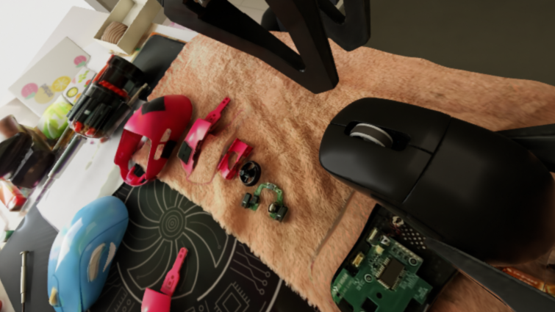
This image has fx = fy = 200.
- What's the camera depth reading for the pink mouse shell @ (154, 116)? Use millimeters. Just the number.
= 216
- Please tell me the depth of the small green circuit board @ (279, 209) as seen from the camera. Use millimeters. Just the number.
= 172
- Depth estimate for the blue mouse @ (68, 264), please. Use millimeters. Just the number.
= 190
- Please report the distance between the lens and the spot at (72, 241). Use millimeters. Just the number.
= 193
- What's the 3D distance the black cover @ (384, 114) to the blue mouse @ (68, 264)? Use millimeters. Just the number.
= 295
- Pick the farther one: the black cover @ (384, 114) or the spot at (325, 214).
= spot at (325, 214)
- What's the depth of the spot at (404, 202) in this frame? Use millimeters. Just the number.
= 100
